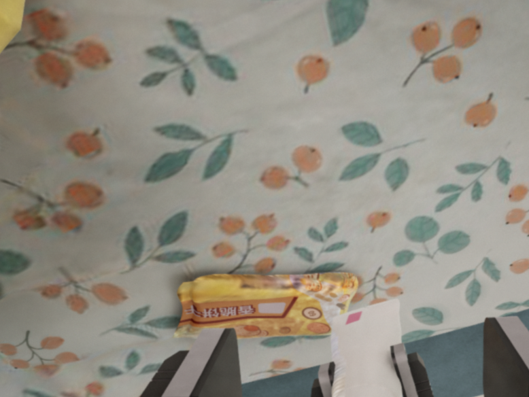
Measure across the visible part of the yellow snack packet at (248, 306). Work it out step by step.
Real size ≈ 15.1 cm
Endpoints: (182, 307), (348, 305)
Apparent size = √((348 − 182)² + (307 − 305)²) = 166 px
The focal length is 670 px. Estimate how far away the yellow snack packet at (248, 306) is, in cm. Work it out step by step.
Depth = focal length × real size / apparent size = 670 × 15.1 / 166 = 60.9 cm
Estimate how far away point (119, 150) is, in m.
0.46
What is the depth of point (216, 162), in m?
0.49
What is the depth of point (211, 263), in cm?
57.4
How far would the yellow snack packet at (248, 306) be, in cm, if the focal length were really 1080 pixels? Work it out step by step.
Depth = focal length × real size / apparent size = 1080 × 15.1 / 166 = 98.2 cm
